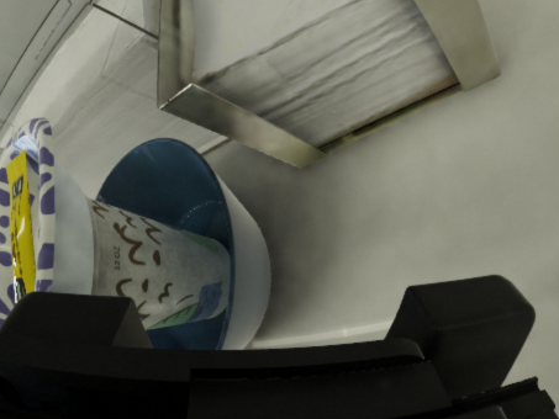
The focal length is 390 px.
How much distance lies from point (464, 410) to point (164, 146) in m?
0.231

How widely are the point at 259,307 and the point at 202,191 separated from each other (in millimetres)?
100

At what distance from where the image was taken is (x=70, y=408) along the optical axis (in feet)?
0.137

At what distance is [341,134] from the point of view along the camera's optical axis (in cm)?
22.4

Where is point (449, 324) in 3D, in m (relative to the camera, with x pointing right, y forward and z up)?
(0.024, 0.049, -0.016)

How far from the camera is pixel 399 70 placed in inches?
6.88

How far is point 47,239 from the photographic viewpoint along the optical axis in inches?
4.72

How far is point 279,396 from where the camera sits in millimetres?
40

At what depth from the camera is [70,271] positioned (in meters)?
0.141

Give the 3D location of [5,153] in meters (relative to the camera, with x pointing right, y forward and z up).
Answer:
(-0.160, 0.187, 0.030)

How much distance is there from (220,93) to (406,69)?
94 millimetres

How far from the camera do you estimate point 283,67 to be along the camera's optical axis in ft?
0.566

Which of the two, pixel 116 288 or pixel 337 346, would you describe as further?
pixel 116 288

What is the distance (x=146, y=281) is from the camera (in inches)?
7.67

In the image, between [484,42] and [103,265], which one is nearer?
[484,42]

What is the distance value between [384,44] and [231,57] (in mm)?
71

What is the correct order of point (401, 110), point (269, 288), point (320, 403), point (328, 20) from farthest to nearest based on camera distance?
point (269, 288) → point (401, 110) → point (328, 20) → point (320, 403)
